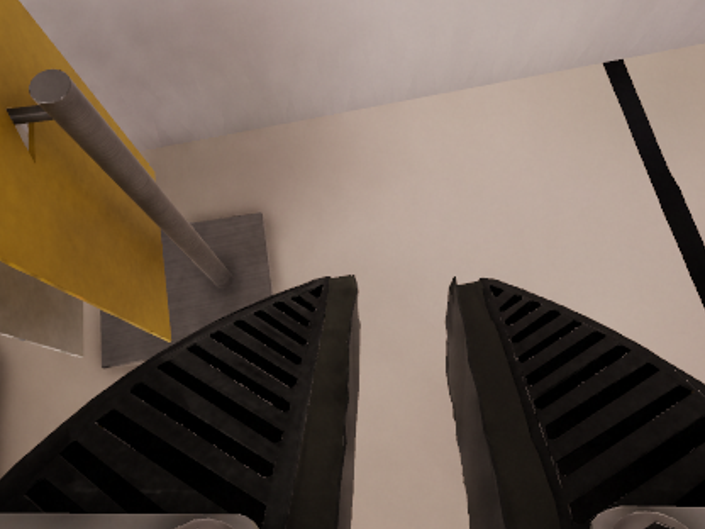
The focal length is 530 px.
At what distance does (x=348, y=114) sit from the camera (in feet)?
1.329

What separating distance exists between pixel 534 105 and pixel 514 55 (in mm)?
44

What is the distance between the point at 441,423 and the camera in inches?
13.14

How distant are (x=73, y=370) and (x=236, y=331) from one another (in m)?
0.314

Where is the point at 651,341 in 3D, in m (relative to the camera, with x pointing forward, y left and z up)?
(0.346, -0.203, -0.052)

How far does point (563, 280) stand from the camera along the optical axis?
36.1 centimetres

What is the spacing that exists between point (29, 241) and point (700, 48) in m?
0.489

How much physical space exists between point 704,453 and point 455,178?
1.121ft

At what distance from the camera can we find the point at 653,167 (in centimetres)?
38.6

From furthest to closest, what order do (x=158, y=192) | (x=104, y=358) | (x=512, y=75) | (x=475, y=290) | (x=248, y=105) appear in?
(x=512, y=75) → (x=248, y=105) → (x=104, y=358) → (x=158, y=192) → (x=475, y=290)

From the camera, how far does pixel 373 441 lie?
33.1 cm

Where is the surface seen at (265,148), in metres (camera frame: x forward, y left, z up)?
(0.397, 0.063, 0.085)

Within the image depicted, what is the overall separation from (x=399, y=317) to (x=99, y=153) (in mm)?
217

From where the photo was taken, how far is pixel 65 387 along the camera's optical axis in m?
0.347

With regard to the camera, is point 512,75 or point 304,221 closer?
point 304,221

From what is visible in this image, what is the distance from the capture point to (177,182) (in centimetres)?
39.0

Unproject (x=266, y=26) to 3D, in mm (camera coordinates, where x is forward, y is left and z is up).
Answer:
(310, 48, 137)

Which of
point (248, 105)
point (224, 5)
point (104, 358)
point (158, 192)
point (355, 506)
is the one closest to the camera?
point (158, 192)

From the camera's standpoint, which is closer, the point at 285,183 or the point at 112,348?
the point at 112,348

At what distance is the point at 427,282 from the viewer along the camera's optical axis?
363 millimetres

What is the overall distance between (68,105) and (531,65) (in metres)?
0.338

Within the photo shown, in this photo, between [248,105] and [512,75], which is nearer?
[248,105]

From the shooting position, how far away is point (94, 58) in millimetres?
308
